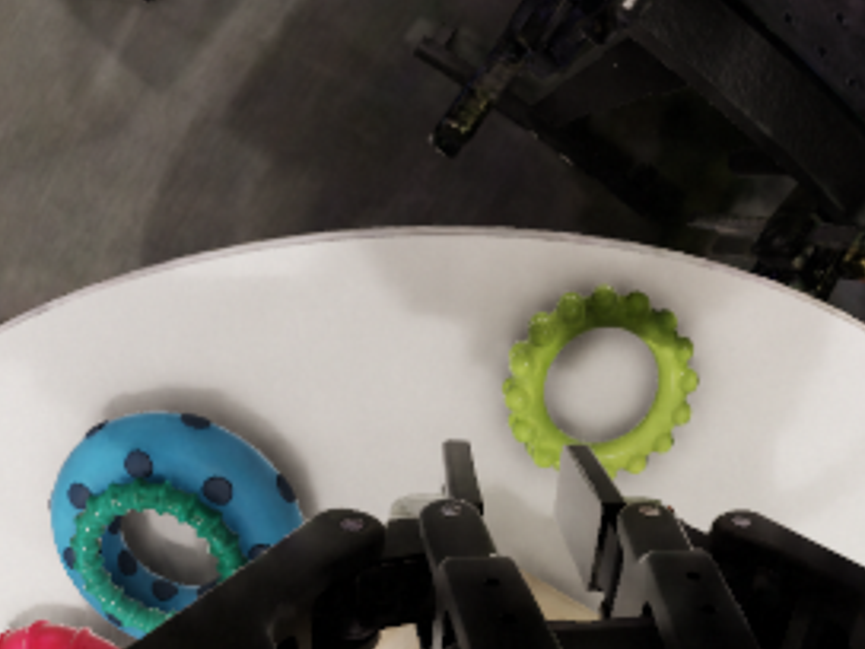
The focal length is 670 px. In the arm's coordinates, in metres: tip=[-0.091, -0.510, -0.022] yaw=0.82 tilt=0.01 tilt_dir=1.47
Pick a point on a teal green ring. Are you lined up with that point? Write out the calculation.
Teal green ring: pixel (160, 501)
Going straight down, the gripper lands at: (485, 399)
Gap right in the picture ≈ -0.103 m
Gap up in the picture ≈ -0.025 m
Picture right, in the arm's axes = (cos(yaw), sin(yaw)) = (cos(0.82), sin(0.82)) = (0.682, 0.731)
Picture up, in the arm's axes = (-sin(yaw), cos(yaw)) = (-0.731, 0.682)
Move = gap right × picture right + gap up × picture up = -0.103 × (0.682, 0.731) + (-0.025) × (-0.731, 0.682) = (-0.052, -0.092) m
Goal = tip + move = (-0.091, -0.510) + (-0.052, -0.092) = (-0.143, -0.602) m
Length of the move = √((-0.052)² + (-0.092)²) = 0.106 m
Lined up (within 0.02 m)? 0.106 ≥ 0.02, so no
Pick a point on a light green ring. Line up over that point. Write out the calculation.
Light green ring: pixel (539, 354)
Going straight down, the gripper lands at: (485, 399)
Gap right in the picture ≈ 0.014 m
Gap up in the picture ≈ 0.020 m
Picture right, in the arm's axes = (cos(yaw), sin(yaw)) = (cos(0.82), sin(0.82)) = (0.682, 0.731)
Picture up, in the arm's axes = (-sin(yaw), cos(yaw)) = (-0.731, 0.682)
Move = gap right × picture right + gap up × picture up = 0.014 × (0.682, 0.731) + 0.020 × (-0.731, 0.682) = (-0.005, 0.024) m
Goal = tip + move = (-0.091, -0.510) + (-0.005, 0.024) = (-0.096, -0.486) m
Length of the move = √((-0.005)² + 0.024²) = 0.025 m
Already lined up (within 0.02 m)? 0.025 ≥ 0.02, so no
